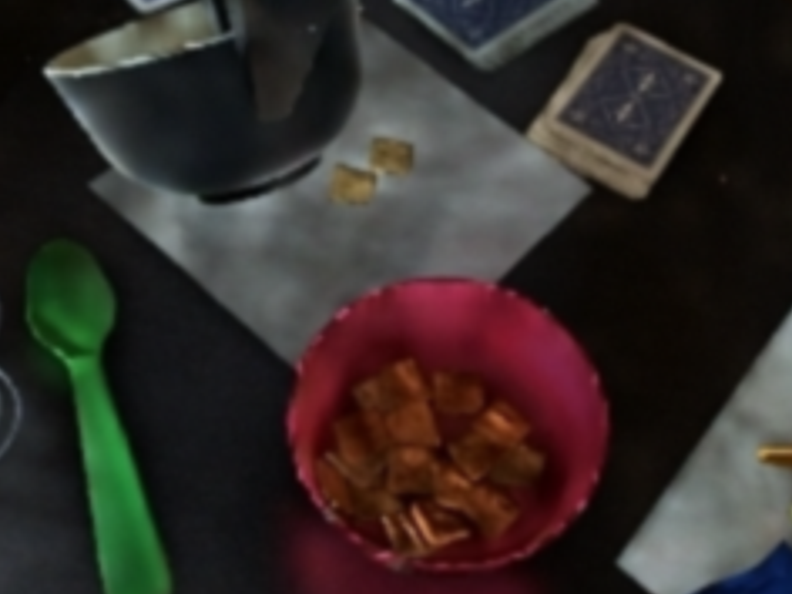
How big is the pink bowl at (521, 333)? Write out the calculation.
Physical span: about 12.0 cm
Opposite edges: (337, 315), (557, 535)
Apparent span = sqrt((557 - 337)^2 + (535 - 315)^2) = 311 px
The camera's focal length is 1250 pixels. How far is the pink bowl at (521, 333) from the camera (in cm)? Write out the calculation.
Depth = focal length * physical span / apparent span = 1250 * 12.0 / 311 = 48.2 cm
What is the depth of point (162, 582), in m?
0.452
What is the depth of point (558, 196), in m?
0.598
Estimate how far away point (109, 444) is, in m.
0.474
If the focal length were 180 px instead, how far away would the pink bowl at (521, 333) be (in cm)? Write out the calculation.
Depth = focal length * physical span / apparent span = 180 * 12.0 / 311 = 6.9 cm
